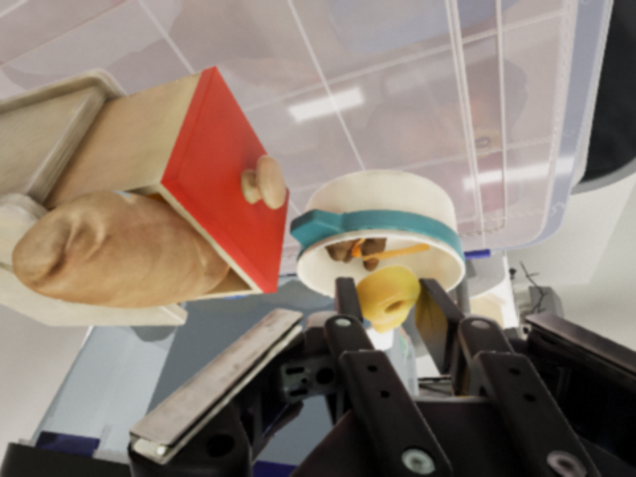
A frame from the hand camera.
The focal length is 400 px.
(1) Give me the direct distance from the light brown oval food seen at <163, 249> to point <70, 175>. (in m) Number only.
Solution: 0.084
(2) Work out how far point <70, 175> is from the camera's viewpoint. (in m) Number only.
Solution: 0.216
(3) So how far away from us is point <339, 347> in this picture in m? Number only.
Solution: 0.112
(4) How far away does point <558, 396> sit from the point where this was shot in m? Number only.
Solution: 0.121
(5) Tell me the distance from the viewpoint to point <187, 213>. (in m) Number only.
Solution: 0.201
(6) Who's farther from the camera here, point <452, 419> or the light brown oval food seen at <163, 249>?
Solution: light brown oval food seen at <163, 249>
